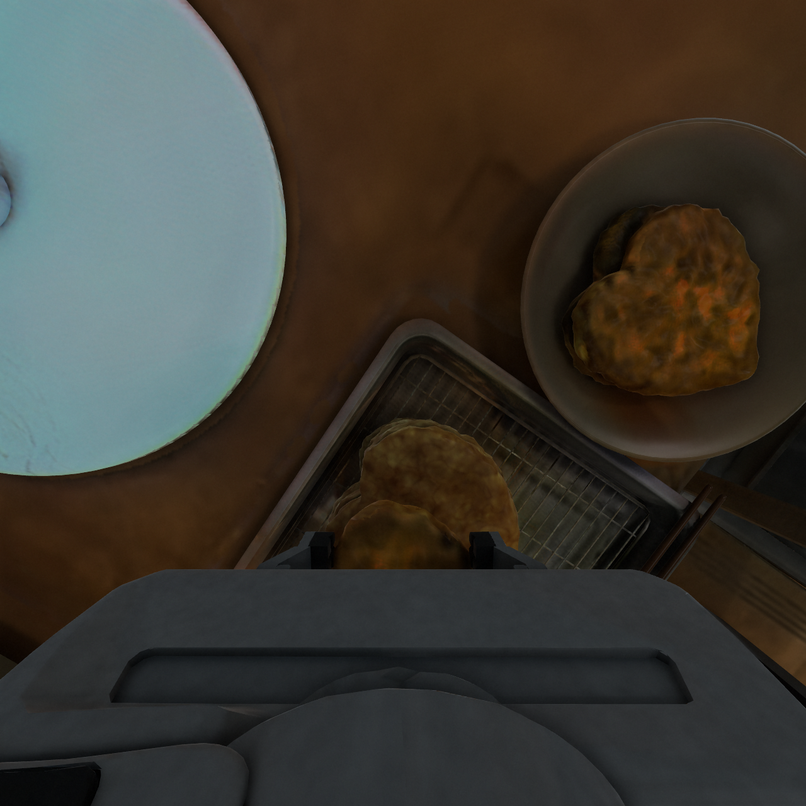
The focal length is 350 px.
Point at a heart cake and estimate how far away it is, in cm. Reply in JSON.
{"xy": [668, 281], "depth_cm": 22.3}
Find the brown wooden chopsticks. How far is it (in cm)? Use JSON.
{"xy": [713, 509], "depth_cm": 26.8}
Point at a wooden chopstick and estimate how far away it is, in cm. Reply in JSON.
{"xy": [648, 568], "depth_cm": 26.9}
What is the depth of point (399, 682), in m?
0.072
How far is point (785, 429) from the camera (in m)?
0.506
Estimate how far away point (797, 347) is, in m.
0.243
